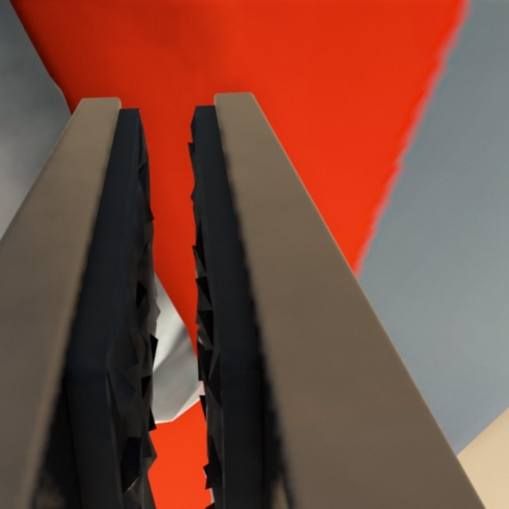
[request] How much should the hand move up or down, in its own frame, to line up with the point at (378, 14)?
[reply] 15 millimeters up
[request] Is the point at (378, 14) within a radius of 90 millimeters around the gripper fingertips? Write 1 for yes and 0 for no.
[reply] 1
